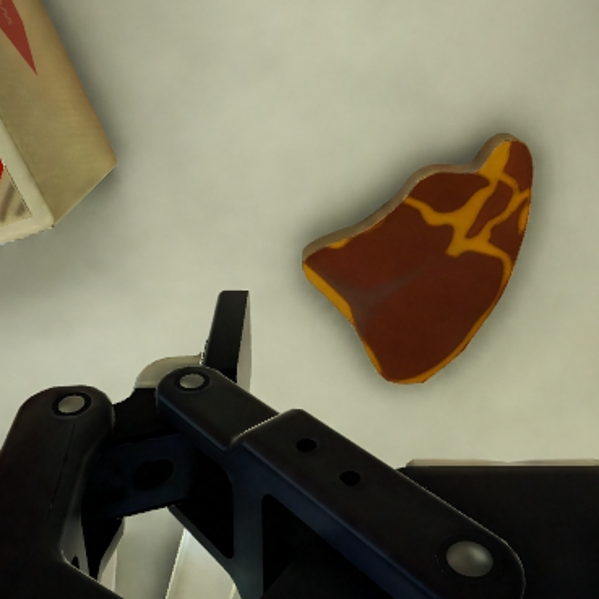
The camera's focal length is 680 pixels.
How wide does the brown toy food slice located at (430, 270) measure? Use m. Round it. 0.07
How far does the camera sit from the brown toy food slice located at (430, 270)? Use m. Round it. 0.23
